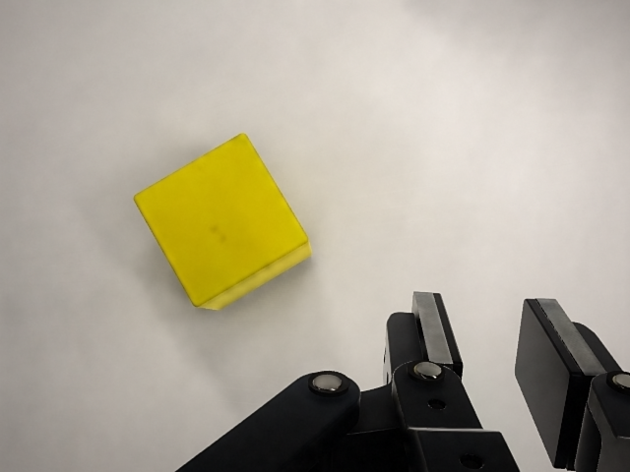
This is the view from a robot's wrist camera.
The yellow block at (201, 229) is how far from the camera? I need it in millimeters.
approx. 247 millimeters
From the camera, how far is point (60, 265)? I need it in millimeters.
approx. 298 millimeters
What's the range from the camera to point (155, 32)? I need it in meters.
approx. 0.311 meters
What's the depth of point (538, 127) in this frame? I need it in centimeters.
approx. 30.1 centimeters
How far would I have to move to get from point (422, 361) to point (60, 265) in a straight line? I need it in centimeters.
approx. 22.1 centimeters
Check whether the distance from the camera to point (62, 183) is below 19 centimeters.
no
